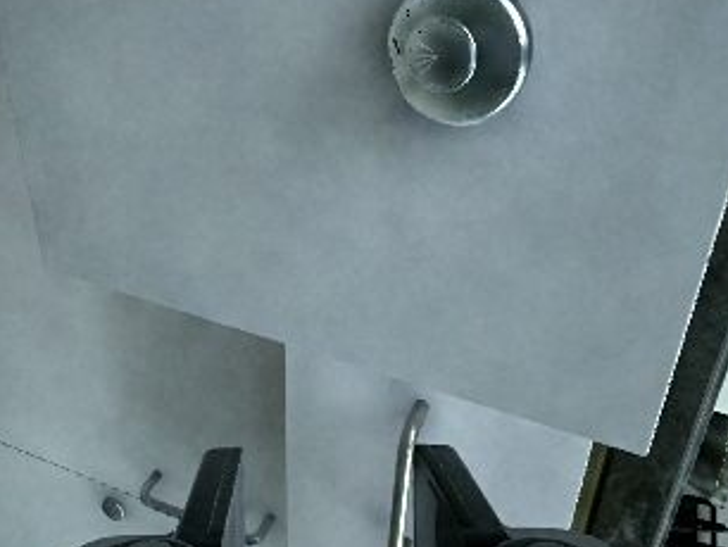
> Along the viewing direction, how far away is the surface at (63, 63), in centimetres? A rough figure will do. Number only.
16
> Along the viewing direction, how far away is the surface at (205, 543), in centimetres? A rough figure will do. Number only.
8
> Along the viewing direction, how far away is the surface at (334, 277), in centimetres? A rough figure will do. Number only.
16
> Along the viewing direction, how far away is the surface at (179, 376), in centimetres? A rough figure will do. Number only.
55
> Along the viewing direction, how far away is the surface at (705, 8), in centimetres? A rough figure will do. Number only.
11
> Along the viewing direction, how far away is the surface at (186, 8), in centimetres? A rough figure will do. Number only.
14
